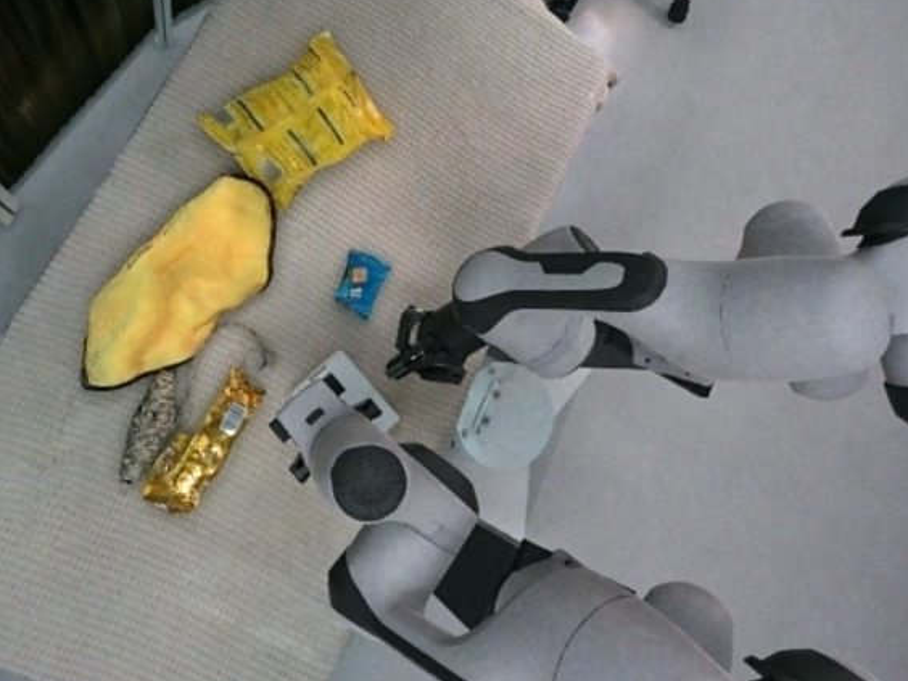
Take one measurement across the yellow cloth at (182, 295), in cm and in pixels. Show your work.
Actual size ≈ 14.8 cm
Opposite edges: (138, 249), (214, 328)
Size in pixels = sqrt((214 - 138)^2 + (328 - 249)^2) = 110 px
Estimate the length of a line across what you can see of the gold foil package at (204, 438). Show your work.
Actual size ≈ 19.7 cm
Opposite edges: (162, 507), (244, 373)
Size in pixels = sqrt((244 - 162)^2 + (507 - 373)^2) = 157 px
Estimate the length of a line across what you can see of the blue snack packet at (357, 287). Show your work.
Actual size ≈ 8.2 cm
Opposite edges: (349, 306), (372, 256)
Size in pixels = sqrt((372 - 349)^2 + (306 - 256)^2) = 55 px
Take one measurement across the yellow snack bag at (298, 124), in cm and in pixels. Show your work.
Actual size ≈ 21.4 cm
Opposite edges: (241, 164), (360, 82)
Size in pixels = sqrt((360 - 241)^2 + (164 - 82)^2) = 145 px
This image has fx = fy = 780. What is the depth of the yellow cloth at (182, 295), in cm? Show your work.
Distance = focal length * actual size / size in pixels = 780 * 14.8 / 110 = 104.9 cm
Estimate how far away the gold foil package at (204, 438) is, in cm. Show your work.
Distance = focal length * actual size / size in pixels = 780 * 19.7 / 157 = 97.9 cm
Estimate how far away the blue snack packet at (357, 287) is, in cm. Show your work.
Distance = focal length * actual size / size in pixels = 780 * 8.2 / 55 = 116.3 cm
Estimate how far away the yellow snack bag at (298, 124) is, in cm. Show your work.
Distance = focal length * actual size / size in pixels = 780 * 21.4 / 145 = 115.1 cm
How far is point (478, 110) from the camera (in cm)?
124.5
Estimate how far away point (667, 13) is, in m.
2.275
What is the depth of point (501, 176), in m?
1.245
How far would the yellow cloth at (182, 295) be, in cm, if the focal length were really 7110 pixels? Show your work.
Distance = focal length * actual size / size in pixels = 7110 * 14.8 / 110 = 956.6 cm
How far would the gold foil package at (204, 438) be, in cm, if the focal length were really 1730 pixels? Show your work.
Distance = focal length * actual size / size in pixels = 1730 * 19.7 / 157 = 217.1 cm
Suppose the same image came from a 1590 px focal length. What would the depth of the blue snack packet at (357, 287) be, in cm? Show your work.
Distance = focal length * actual size / size in pixels = 1590 * 8.2 / 55 = 237.1 cm
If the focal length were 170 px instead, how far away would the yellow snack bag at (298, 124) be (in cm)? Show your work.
Distance = focal length * actual size / size in pixels = 170 * 21.4 / 145 = 25.1 cm
